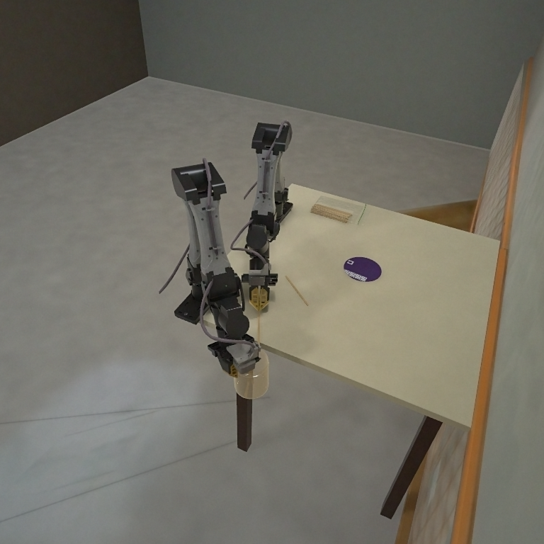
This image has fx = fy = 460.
what is distance between the purple round sticker near x=368, y=273 and the clear zip bag near x=326, y=211
[cm] 35
Give me the depth of the purple round sticker near x=368, y=273. [cm] 143
Which is farther from the spot the photo was taken from, the clear zip bag near x=326, y=211 or pixel x=310, y=319? clear zip bag near x=326, y=211
How far do you reckon pixel x=328, y=348 is from pixel x=371, y=246? [cm] 48
which of pixel x=328, y=348 and pixel x=445, y=229 does the camera see from farther away pixel x=445, y=229
What's the as-the-crow-flies distance from pixel x=380, y=370 to pixel x=310, y=319? [cm] 24
